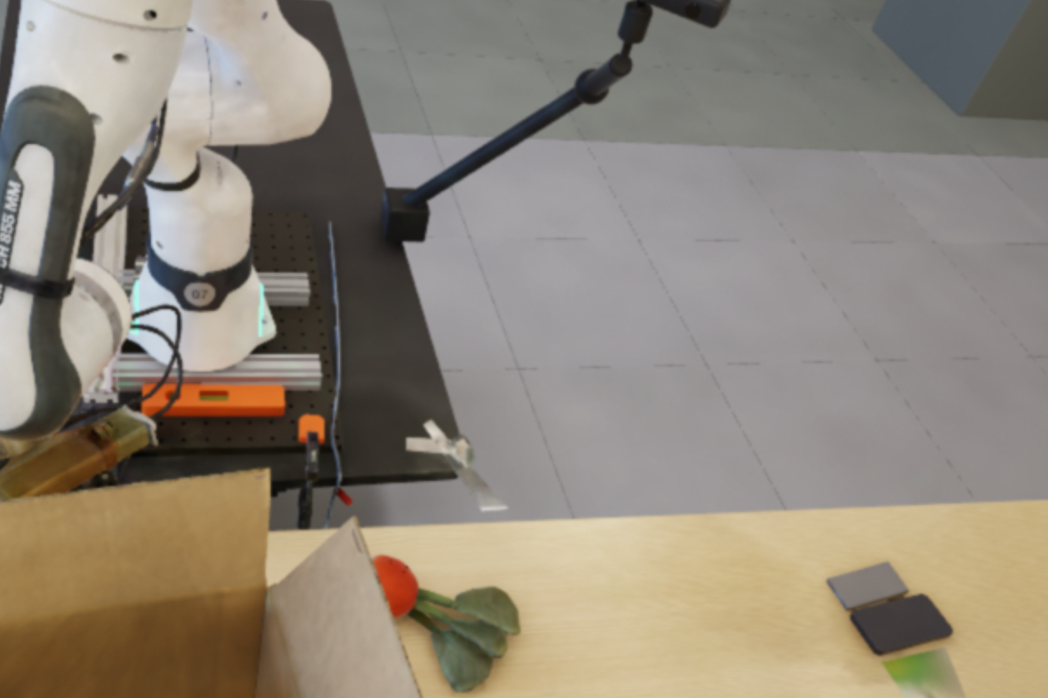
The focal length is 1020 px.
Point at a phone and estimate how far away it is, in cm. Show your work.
Position in the image: (908, 631)
Edge pixels: (894, 600), (908, 649)
Span in the image = sqrt((908 - 894)**2 + (649 - 600)**2) = 51 px
True span ~ 6.2 cm
Distance = focal length * true span / span in the image = 1020 * 6.2 / 51 = 124.0 cm
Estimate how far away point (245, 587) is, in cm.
78.8
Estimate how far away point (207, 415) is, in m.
1.202
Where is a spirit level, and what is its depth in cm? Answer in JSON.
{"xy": [191, 405], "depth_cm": 118.8}
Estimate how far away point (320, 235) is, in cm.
149.8
